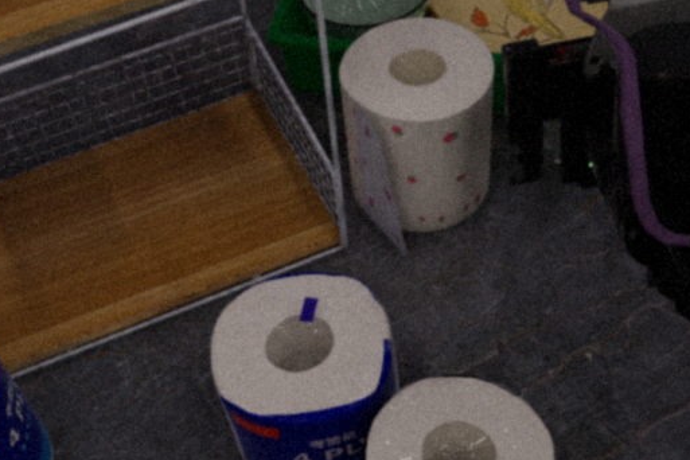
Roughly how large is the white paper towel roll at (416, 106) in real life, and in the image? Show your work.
True size ~ 15.5 cm
Endpoints: (416, 17), (416, 231)
Apparent size = 231 - 17 = 214 px
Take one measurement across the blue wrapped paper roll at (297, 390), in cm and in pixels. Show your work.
True size ~ 10.5 cm
Endpoints: (221, 402), (398, 375)
Apparent size = sqrt((398 - 221)**2 + (402 - 375)**2) = 179 px
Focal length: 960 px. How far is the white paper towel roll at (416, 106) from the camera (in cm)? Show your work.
Depth = focal length * true size / apparent size = 960 * 15.5 / 214 = 69.5 cm
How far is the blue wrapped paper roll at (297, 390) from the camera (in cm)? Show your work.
Depth = focal length * true size / apparent size = 960 * 10.5 / 179 = 56.3 cm
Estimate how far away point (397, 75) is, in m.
0.696
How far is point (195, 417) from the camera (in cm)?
66.2
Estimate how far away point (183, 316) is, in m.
0.712
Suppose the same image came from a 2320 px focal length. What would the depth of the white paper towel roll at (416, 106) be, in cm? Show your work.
Depth = focal length * true size / apparent size = 2320 * 15.5 / 214 = 168.0 cm
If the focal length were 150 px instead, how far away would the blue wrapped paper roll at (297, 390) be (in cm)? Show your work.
Depth = focal length * true size / apparent size = 150 * 10.5 / 179 = 8.8 cm
